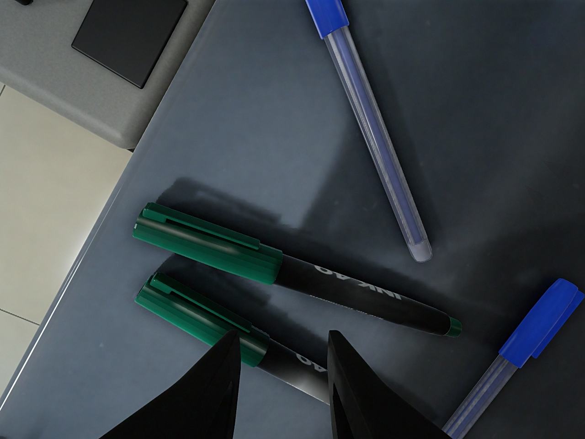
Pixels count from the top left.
| nearest to cam (the surface at 1,337|the blue pen at 404,203) | blue pen at 404,203 |
| the surface at 247,115 distance to camera (millimeters) | 128 |
| the surface at 109,429 distance from viewpoint (millimeters) | 146 |
